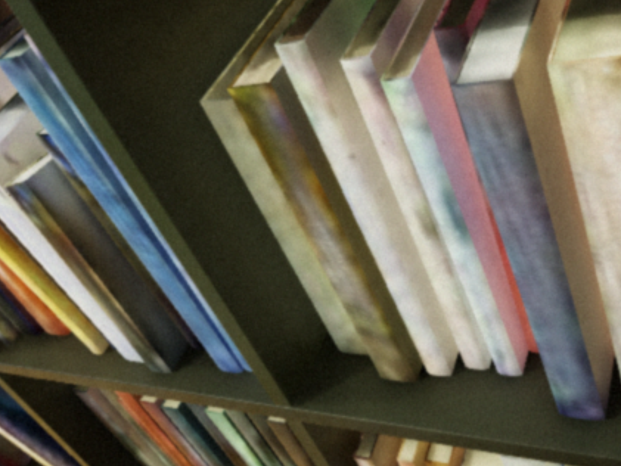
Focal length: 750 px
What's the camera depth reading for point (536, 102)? Approximately 32.4cm.
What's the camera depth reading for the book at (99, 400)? Approximately 80.2cm.
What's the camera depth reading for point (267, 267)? Approximately 50.2cm.
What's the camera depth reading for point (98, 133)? Approximately 39.0cm.
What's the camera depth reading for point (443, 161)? Approximately 38.0cm.
